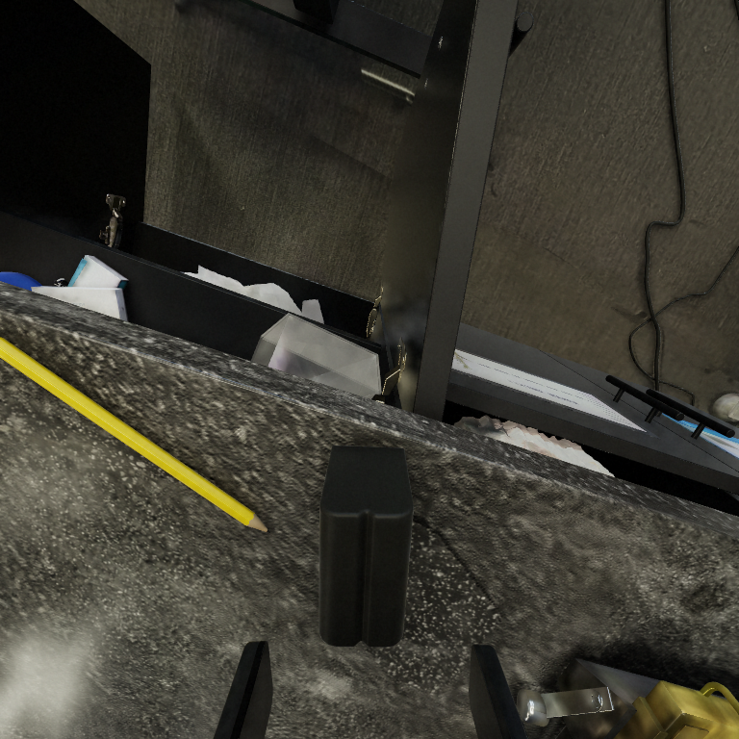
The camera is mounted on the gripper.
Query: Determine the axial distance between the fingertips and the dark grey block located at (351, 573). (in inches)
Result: 1.4 inches
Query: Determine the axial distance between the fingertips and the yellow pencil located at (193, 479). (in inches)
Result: 3.3 inches
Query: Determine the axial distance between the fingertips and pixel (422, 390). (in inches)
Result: 5.0 inches
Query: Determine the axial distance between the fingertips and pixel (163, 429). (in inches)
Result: 3.4 inches
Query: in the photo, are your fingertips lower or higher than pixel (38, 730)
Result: higher
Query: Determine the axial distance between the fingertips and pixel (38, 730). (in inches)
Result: 5.0 inches
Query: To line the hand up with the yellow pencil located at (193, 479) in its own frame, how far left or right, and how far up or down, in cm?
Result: left 9.4 centimetres / up 1.9 centimetres
